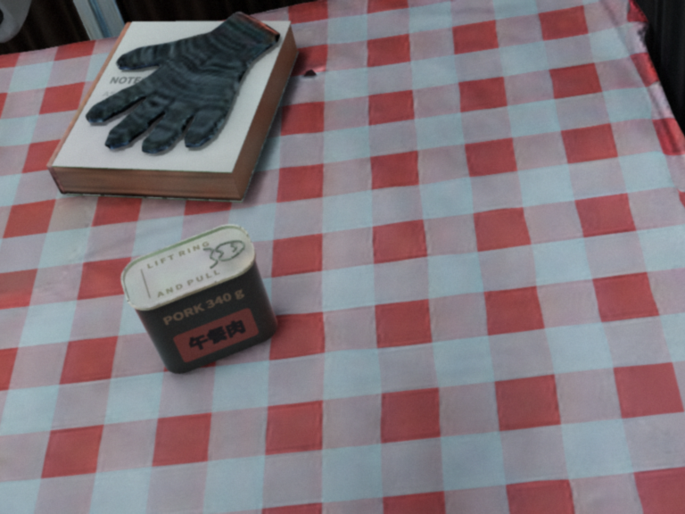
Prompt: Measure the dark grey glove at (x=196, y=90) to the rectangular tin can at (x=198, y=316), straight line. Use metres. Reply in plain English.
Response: Straight-line distance, the dark grey glove at (x=196, y=90) to the rectangular tin can at (x=198, y=316): 0.268 m.

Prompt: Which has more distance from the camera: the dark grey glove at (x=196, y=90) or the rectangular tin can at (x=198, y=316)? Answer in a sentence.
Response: Of the rectangular tin can at (x=198, y=316) and the dark grey glove at (x=196, y=90), the camera is farther from the dark grey glove.

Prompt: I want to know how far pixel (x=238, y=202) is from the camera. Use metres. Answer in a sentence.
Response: From the viewpoint of this photo, pixel (x=238, y=202) is 0.929 m away.

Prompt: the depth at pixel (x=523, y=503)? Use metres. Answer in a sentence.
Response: In camera coordinates, pixel (x=523, y=503) has a depth of 0.698 m.

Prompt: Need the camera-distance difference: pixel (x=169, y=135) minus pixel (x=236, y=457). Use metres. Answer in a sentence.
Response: The depth of pixel (x=169, y=135) minus the depth of pixel (x=236, y=457) comes out to 0.174 m.

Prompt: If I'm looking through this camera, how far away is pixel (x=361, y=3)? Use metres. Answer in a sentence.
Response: In camera coordinates, pixel (x=361, y=3) has a depth of 1.088 m.

